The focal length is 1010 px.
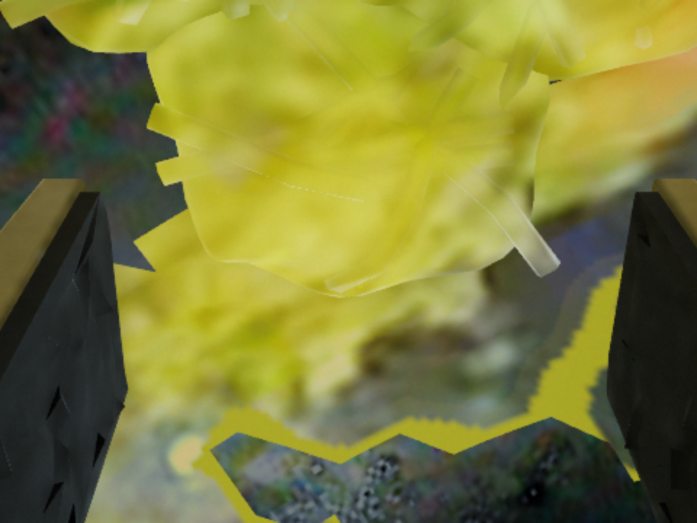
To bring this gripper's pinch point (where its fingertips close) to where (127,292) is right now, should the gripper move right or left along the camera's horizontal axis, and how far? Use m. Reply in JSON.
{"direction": "left", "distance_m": 0.035}

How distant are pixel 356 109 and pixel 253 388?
52mm

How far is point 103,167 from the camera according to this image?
14.5 centimetres

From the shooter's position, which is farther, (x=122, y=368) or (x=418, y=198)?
(x=418, y=198)

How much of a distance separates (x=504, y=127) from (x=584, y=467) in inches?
2.33

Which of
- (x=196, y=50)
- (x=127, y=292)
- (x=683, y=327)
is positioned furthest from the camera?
(x=127, y=292)

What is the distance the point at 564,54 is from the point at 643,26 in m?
0.010

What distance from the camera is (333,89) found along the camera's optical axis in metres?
0.129

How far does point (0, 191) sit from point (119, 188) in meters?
0.017

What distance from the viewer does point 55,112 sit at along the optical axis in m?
0.140

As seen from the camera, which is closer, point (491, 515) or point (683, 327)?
point (683, 327)

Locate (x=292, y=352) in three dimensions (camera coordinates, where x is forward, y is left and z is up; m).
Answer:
(0.155, 0.009, -0.014)

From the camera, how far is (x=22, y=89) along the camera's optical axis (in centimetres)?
13.8

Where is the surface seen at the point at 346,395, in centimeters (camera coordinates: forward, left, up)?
(15.9, 0.0, -2.1)

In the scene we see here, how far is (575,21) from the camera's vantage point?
123 mm

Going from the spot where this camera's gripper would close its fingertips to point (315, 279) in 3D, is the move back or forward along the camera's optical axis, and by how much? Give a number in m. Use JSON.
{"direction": "forward", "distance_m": 0.038}

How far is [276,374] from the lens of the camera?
0.518 ft

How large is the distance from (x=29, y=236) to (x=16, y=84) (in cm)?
5.9

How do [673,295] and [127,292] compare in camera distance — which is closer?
[673,295]

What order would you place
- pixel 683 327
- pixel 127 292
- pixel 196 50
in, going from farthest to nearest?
1. pixel 127 292
2. pixel 196 50
3. pixel 683 327

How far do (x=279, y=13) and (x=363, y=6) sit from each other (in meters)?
0.011

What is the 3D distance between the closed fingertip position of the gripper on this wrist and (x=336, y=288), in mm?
35

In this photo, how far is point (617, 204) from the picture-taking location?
5.71 inches

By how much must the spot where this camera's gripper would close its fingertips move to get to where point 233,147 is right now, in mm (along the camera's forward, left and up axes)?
(24, 17, 18)

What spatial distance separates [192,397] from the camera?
158 millimetres

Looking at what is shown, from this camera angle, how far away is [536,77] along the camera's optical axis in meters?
0.129

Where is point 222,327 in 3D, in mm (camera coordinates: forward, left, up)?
(153, 19, -10)
